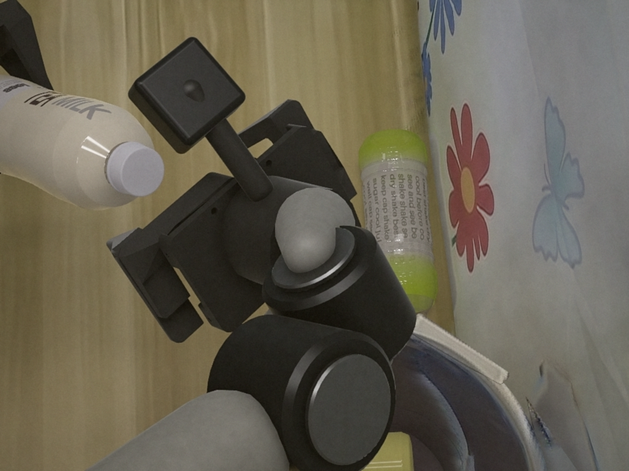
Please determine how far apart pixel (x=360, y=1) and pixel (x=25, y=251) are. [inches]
16.8 inches
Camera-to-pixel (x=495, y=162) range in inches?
43.2 inches
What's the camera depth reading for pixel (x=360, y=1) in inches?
54.1 inches
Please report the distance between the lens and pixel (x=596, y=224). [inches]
34.5 inches
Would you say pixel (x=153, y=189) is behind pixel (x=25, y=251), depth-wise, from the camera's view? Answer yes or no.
No
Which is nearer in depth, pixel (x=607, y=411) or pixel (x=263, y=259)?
Pixel (x=263, y=259)
